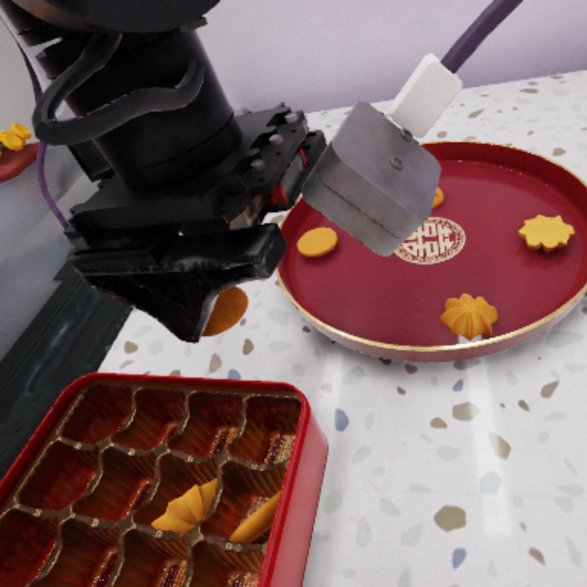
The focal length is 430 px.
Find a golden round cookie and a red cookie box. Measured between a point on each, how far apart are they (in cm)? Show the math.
Golden round cookie: pixel (315, 242), depth ≈ 44.3 cm
Red cookie box: pixel (280, 551), depth ≈ 21.8 cm
Gap in the image plane ≈ 18.2 cm
Depth gap = 44.3 - 21.8 = 22.5 cm
Distance = √(gap in the image plane² + depth gap²) = √(18.2² + 22.5²) = 28.9 cm
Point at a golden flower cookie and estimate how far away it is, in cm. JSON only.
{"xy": [537, 234], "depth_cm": 38.2}
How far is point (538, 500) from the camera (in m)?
0.255
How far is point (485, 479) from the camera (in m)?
0.269
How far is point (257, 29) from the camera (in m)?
0.664
